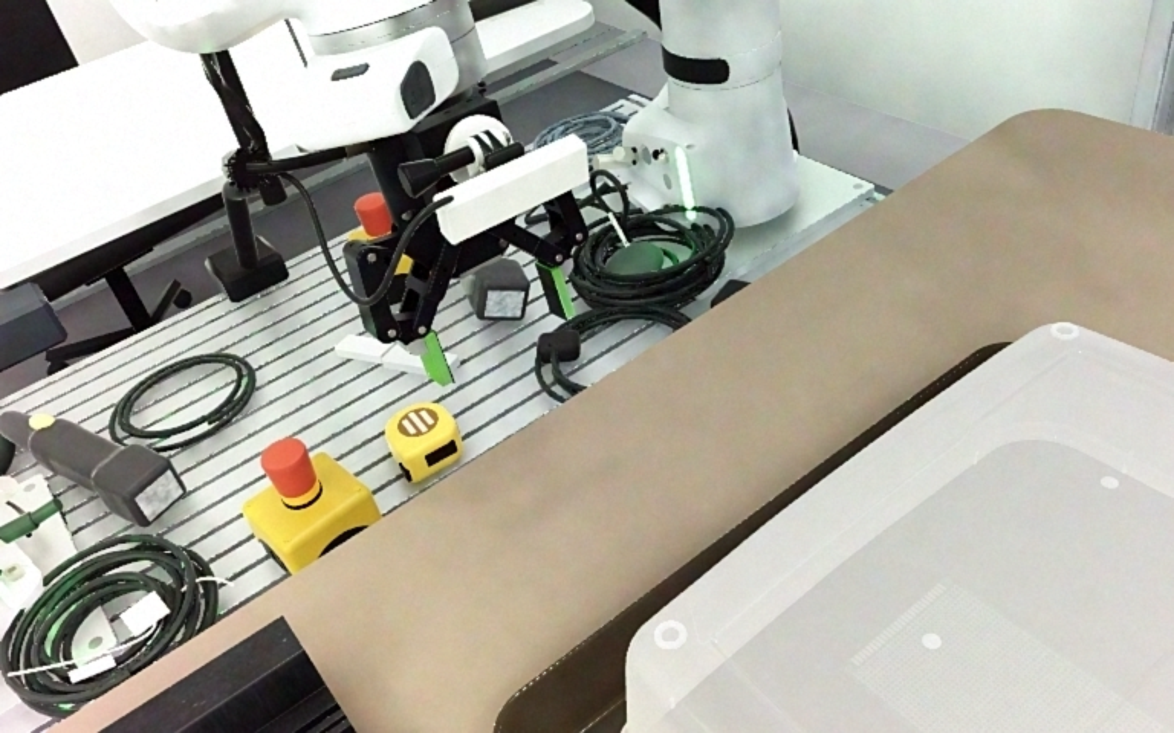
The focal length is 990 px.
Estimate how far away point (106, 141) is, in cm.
128.8
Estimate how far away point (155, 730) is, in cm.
46.2
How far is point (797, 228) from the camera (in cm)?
100.9
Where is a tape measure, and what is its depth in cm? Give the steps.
Position in the image: (421, 425)
Opposite edges: (408, 407), (439, 470)
Apparent size = √((439 − 408)² + (470 − 407)²) = 70 px
True size ≈ 6.3 cm
Distance = focal length × true size / apparent size = 990 × 6.3 / 70 = 89.1 cm
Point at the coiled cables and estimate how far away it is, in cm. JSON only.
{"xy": [126, 538], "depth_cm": 77.5}
